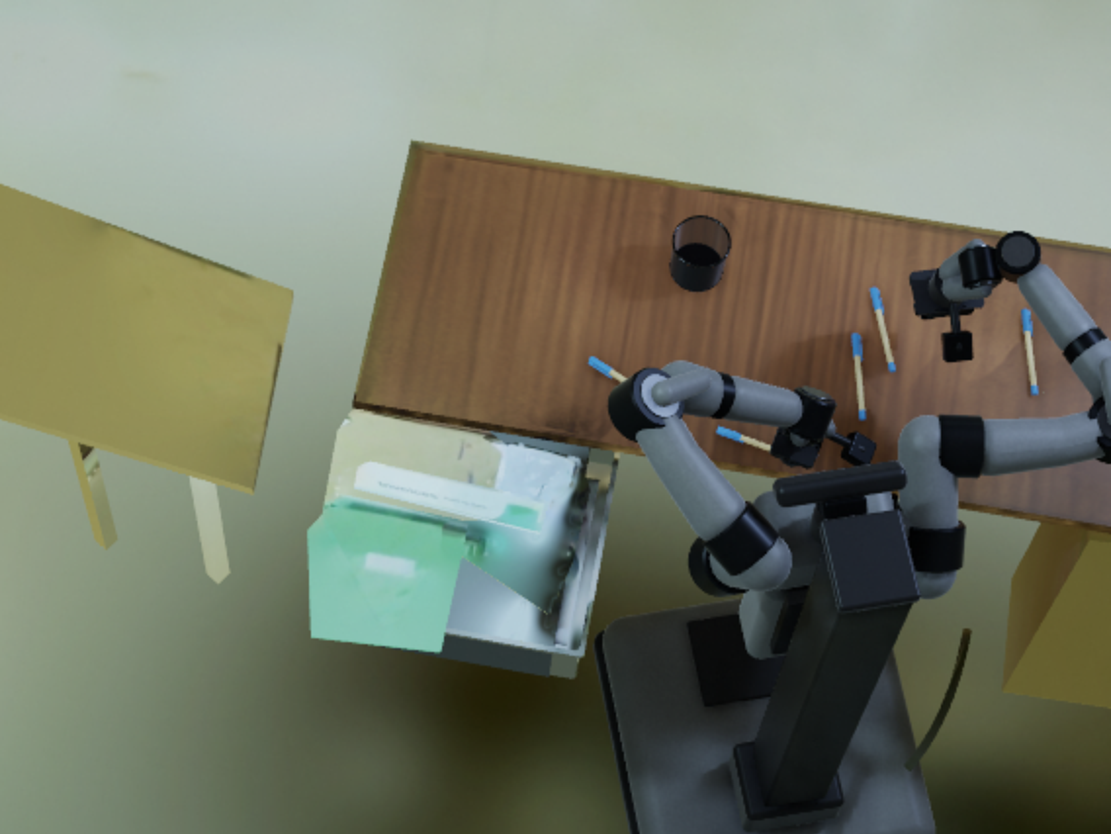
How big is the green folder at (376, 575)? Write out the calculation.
Real size ≈ 21.8 cm
Edge pixels: (309, 561), (453, 592)
Size in the image = √((453 − 309)² + (592 − 561)²) = 147 px
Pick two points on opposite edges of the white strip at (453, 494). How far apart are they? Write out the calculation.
Real size ≈ 28.7 cm
Edge pixels: (357, 471), (545, 517)
Size in the image = √((545 − 357)² + (517 − 471)²) = 194 px
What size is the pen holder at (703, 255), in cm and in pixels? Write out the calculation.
Real size ≈ 11.6 cm
Edge pixels: (695, 291), (705, 215)
Size in the image = √((705 − 695)² + (291 − 215)²) = 77 px
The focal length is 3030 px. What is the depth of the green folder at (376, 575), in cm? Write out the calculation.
Distance from the camera = focal length × real size ÷ size in the image = 3030 × 21.8 ÷ 147 = 449.3 cm
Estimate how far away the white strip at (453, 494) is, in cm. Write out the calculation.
Distance from the camera = focal length × real size ÷ size in the image = 3030 × 28.7 ÷ 194 = 448.3 cm
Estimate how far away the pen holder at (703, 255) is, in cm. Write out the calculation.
Distance from the camera = focal length × real size ÷ size in the image = 3030 × 11.6 ÷ 77 = 456.5 cm
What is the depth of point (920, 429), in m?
4.199
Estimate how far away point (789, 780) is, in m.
4.684
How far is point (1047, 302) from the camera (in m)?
4.266
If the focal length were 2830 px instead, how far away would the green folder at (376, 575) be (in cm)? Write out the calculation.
Distance from the camera = focal length × real size ÷ size in the image = 2830 × 21.8 ÷ 147 = 419.7 cm
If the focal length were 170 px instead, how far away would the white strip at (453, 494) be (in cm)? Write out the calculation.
Distance from the camera = focal length × real size ÷ size in the image = 170 × 28.7 ÷ 194 = 25.1 cm
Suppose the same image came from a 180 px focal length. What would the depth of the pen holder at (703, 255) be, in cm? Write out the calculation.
Distance from the camera = focal length × real size ÷ size in the image = 180 × 11.6 ÷ 77 = 27.1 cm
